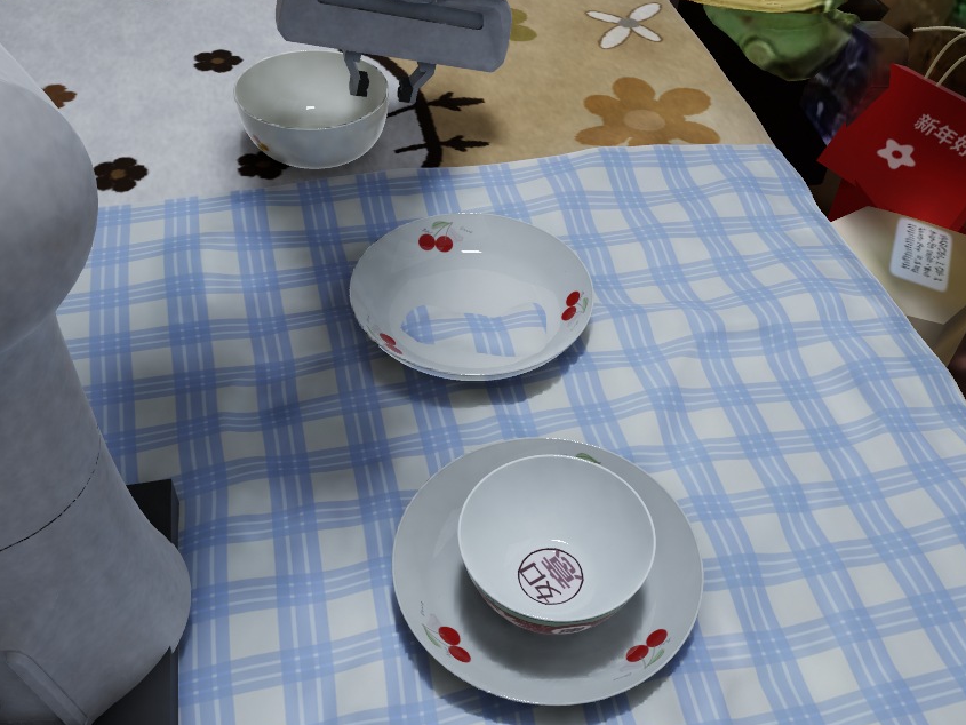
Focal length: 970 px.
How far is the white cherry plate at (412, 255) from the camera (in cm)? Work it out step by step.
True size ≈ 19.0 cm
Opposite edges: (349, 296), (594, 296)
Size in the image = 594 − 349 = 245 px
Distance = focal length × true size ÷ size in the image = 970 × 19.0 ÷ 245 = 75.2 cm
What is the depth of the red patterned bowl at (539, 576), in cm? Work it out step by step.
True size ≈ 11.3 cm
Opposite edges: (489, 474), (621, 607)
Size in the image = √((621 − 489)² + (607 − 474)²) = 187 px
Distance = focal length × true size ÷ size in the image = 970 × 11.3 ÷ 187 = 58.6 cm
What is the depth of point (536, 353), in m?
0.742
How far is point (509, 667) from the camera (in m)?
0.566
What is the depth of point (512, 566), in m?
0.605
